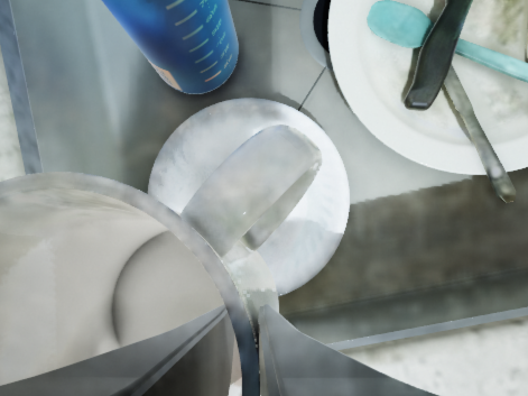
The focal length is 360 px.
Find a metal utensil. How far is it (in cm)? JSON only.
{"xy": [488, 154], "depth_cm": 31.7}
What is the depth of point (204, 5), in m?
0.251
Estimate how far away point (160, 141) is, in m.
0.371
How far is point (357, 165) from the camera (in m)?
0.358
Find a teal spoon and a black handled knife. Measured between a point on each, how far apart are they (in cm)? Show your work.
Teal spoon: pixel (405, 22), depth ≈ 34.0 cm
Black handled knife: pixel (446, 36), depth ≈ 32.0 cm
Offset in the image plane ≈ 3.8 cm
Depth offset = 34.0 - 32.0 = 2.0 cm
Total distance = √(offset in the image plane² + depth offset²) = √(3.8² + 2.0²) = 4.3 cm
